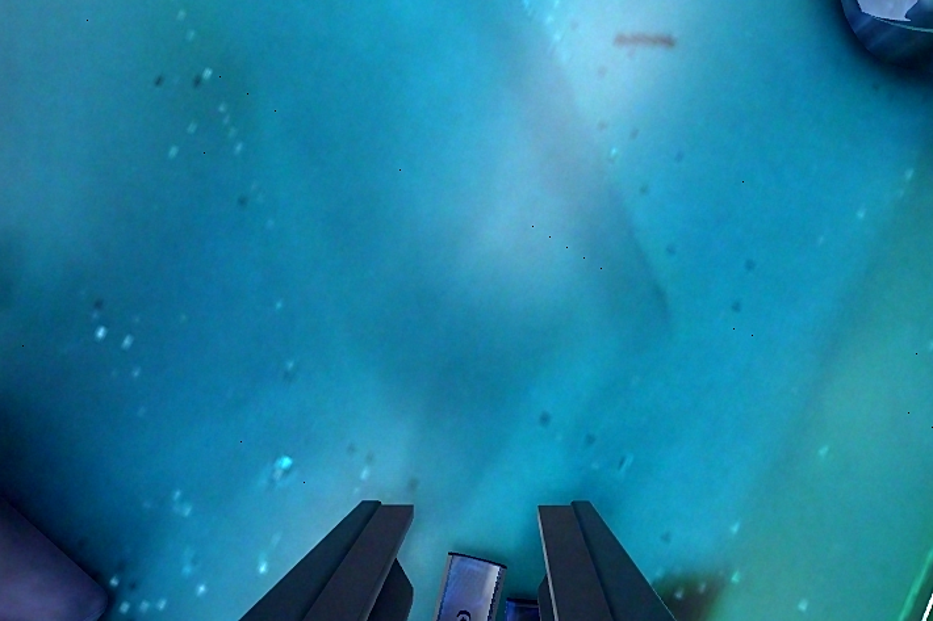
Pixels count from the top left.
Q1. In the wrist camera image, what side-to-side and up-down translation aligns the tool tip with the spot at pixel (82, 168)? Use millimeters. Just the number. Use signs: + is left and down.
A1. [108, -93]

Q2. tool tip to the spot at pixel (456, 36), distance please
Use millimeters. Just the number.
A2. 131

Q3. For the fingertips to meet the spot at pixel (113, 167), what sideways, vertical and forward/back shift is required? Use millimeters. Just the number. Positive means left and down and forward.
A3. [99, -94, 21]

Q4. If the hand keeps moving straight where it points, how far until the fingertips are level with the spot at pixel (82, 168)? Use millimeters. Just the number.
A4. 21

